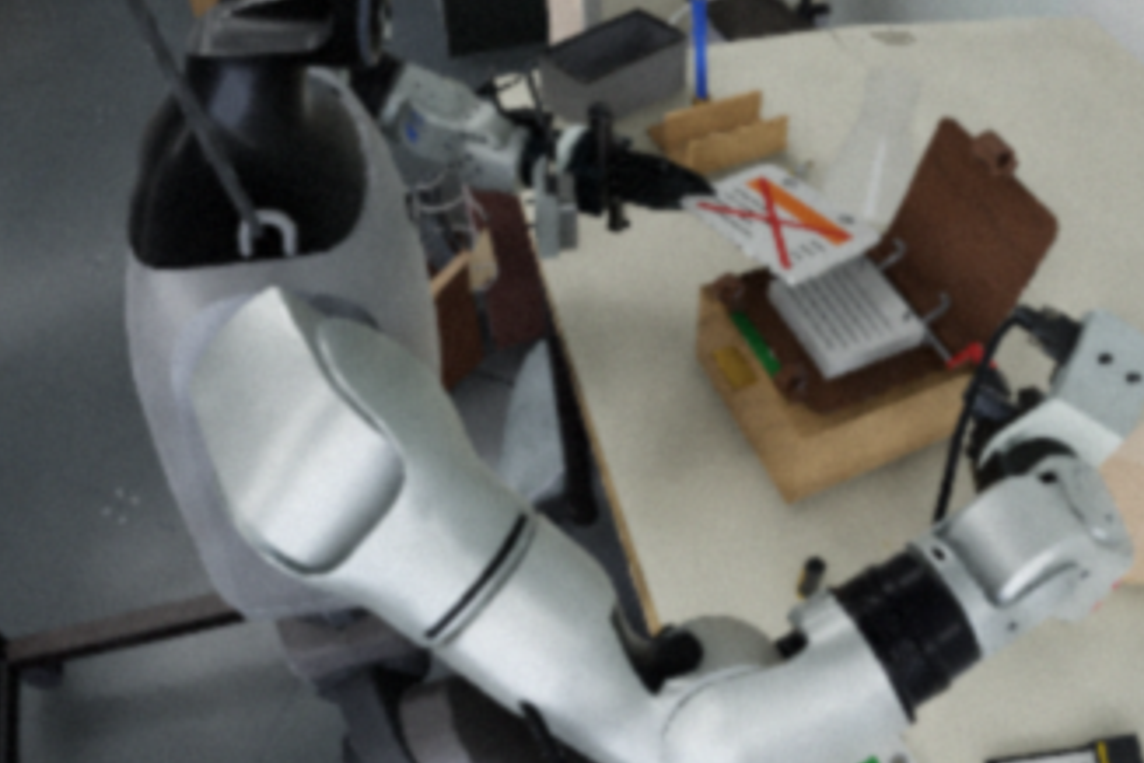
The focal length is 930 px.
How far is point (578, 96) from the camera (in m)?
0.850
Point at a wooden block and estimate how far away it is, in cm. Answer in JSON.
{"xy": [757, 138], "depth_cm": 84.5}
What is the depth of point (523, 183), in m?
0.668
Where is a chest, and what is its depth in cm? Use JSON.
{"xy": [774, 435], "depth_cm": 60.5}
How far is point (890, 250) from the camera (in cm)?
66.6
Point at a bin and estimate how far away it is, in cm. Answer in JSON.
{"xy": [620, 71], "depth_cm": 85.4}
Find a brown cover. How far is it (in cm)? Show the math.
Location: (876, 295)
Edges: (780, 368), (1028, 192)
Size in pixels = sqrt((1028 - 780)**2 + (368 - 192)**2) = 304 px
Actual size ~ 19.8 cm
Depth = focal length * actual size / size in pixels = 930 * 19.8 / 304 = 60.6 cm
